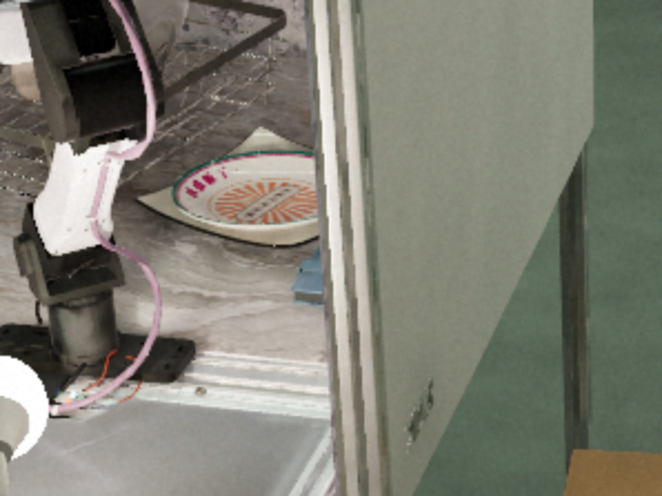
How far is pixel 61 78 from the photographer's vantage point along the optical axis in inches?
83.05

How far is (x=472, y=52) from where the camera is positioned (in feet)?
7.87

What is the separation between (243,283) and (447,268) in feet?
0.83

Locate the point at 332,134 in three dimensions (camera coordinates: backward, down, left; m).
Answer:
(-1.949, -0.086, -0.001)

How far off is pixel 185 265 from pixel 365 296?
0.60 metres

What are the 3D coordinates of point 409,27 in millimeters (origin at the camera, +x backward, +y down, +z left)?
(-2180, -188, -67)

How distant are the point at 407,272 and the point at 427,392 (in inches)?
6.13

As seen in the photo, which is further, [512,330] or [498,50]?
[512,330]

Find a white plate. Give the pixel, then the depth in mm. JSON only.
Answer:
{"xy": [223, 190], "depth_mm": 2696}

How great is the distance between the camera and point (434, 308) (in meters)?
2.35

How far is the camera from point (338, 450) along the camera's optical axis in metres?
2.08

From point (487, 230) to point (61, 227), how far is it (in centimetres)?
46.1

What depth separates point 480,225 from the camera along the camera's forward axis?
249.6 cm

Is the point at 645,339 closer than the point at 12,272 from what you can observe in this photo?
No

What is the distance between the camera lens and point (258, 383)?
7.778 feet

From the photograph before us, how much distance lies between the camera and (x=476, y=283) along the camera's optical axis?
2.50 metres

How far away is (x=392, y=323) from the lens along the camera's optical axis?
220.8 centimetres

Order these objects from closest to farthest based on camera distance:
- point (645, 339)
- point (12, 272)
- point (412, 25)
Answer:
point (412, 25), point (12, 272), point (645, 339)
